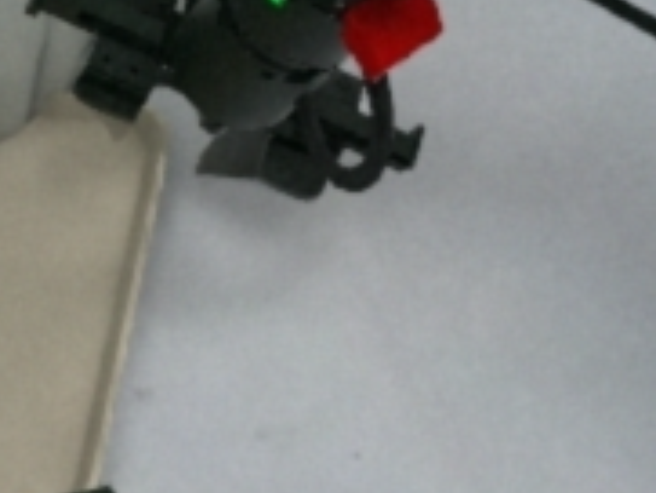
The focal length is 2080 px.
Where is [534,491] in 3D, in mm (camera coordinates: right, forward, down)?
(79, 820, 94)

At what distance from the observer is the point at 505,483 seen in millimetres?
822

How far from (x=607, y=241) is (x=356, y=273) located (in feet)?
0.37

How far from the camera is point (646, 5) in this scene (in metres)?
1.05

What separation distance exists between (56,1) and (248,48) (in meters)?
0.09

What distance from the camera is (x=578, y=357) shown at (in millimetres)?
873

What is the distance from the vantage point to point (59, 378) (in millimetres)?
849

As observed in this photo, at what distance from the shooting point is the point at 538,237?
0.92 meters

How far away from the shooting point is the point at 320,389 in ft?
2.80

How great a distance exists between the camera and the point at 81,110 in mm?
965

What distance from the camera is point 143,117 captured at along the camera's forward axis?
0.96 m

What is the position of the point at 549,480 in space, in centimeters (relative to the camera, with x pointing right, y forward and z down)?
(8.5, 82.5, 9.1)

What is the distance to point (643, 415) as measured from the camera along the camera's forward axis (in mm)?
851

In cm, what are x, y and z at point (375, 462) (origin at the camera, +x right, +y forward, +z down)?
(1.8, 82.7, 8.5)

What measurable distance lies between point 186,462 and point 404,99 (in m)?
0.24
